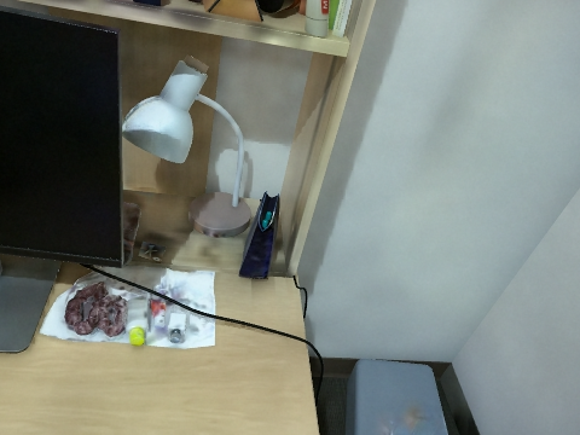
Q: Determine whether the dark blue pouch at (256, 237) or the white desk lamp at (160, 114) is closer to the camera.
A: The white desk lamp
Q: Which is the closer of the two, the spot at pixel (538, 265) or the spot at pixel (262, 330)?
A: The spot at pixel (262, 330)
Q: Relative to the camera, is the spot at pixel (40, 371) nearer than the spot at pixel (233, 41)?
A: Yes
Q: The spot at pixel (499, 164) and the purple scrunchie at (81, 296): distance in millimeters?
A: 972 mm
